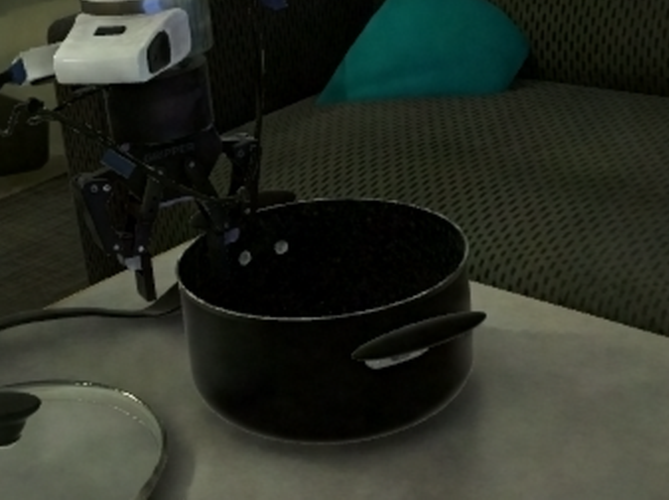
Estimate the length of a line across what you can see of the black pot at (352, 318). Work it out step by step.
True size ≈ 21.7 cm
Opposite edges: (182, 305), (474, 334)
Size in pixels = √((474 - 182)² + (334 - 305)²) = 293 px
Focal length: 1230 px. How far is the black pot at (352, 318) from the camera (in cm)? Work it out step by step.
Distance = focal length × true size / size in pixels = 1230 × 21.7 / 293 = 91.1 cm
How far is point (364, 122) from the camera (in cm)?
156.8
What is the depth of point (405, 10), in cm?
173.2
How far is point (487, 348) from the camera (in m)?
1.000
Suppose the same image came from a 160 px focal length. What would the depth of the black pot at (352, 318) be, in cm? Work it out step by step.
Distance = focal length × true size / size in pixels = 160 × 21.7 / 293 = 11.8 cm
